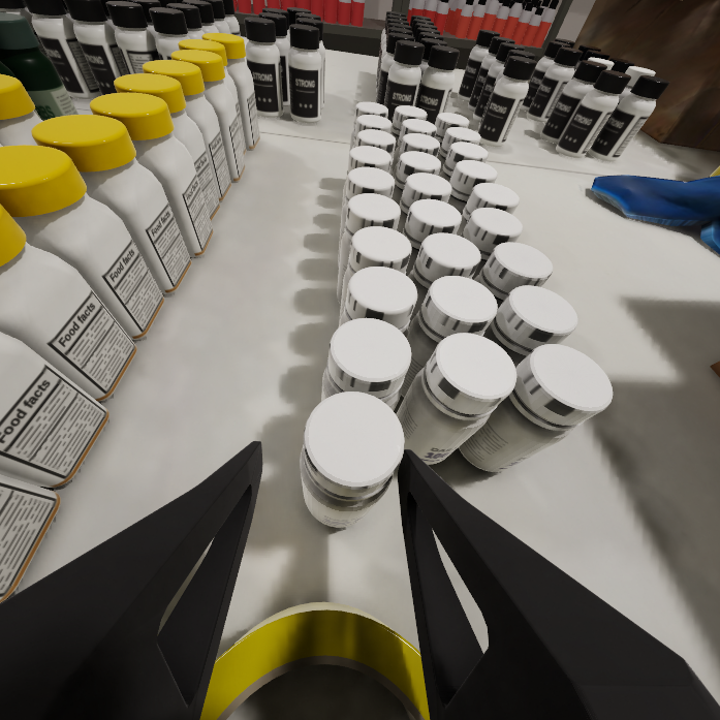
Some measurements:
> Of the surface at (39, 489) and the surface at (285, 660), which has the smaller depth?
the surface at (285, 660)
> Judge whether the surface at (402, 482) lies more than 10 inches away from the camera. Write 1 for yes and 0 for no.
0
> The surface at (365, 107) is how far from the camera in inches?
12.1 inches
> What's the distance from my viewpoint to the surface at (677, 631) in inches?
5.7 inches
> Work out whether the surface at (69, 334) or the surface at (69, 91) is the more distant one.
the surface at (69, 91)
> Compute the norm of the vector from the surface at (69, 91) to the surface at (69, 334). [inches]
22.0 inches
